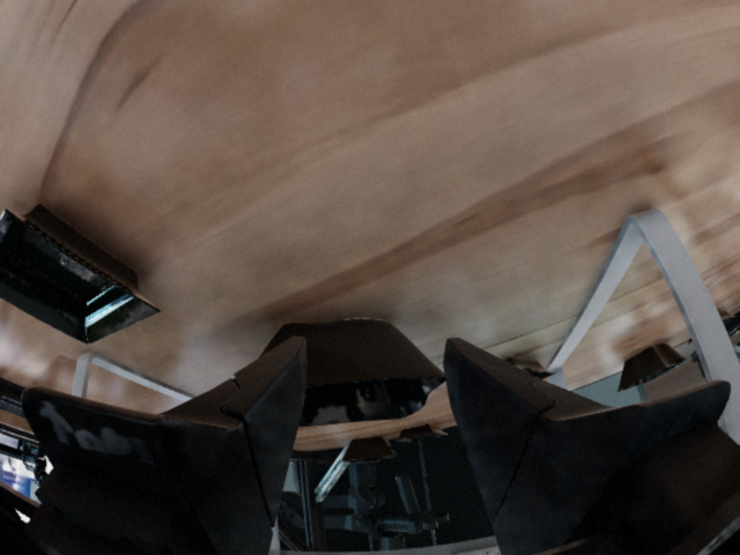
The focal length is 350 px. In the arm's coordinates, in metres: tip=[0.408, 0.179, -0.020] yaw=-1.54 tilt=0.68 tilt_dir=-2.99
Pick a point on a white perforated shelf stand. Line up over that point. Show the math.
White perforated shelf stand: pixel (648, 224)
Where the gripper would land: (364, 270)
Gap right in the picture ≈ 0.107 m
Gap up in the picture ≈ 0.034 m
Picture right, in the arm's axes = (cos(yaw), sin(yaw)) = (cos(-1.54), sin(-1.54)) = (0.031, -1.000)
Picture up, in the arm's axes = (-sin(yaw), cos(yaw)) = (1.000, 0.031)
Move = gap right × picture right + gap up × picture up = 0.107 × (0.031, -1.000) + 0.034 × (1.000, 0.031) = (0.037, -0.106) m
New position = tip + move = (0.408, 0.179) + (0.037, -0.106) = (0.445, 0.073) m
Distance to move = √(0.037² + (-0.106)²) = 0.112 m
Lined up already (within 0.02 m)? 0.112 ≥ 0.02, so no
